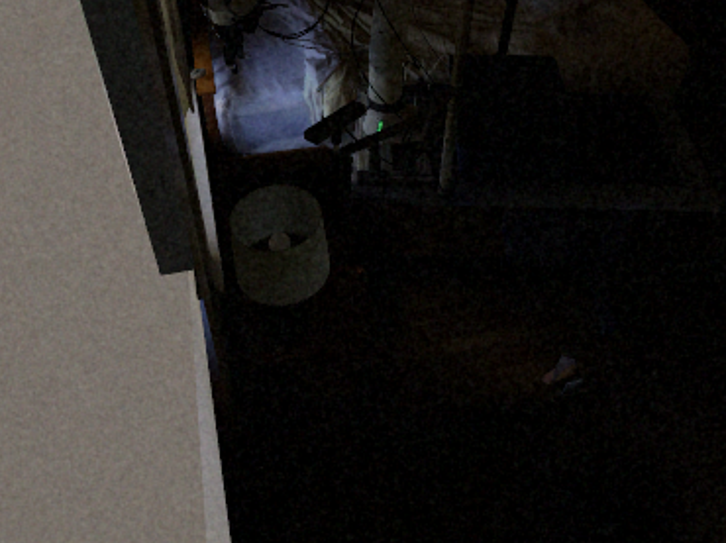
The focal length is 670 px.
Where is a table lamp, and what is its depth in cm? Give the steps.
Pixel: (279, 285)
Endpoints: (235, 270), (329, 257)
Span in pixels = sqrt((329 - 235)**2 + (270 - 257)**2) = 95 px
True span ~ 26.5 cm
Depth = focal length * true span / span in pixels = 670 * 26.5 / 95 = 186.9 cm
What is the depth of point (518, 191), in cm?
220.9
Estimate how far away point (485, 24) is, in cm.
297.8
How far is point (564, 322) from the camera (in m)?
2.828
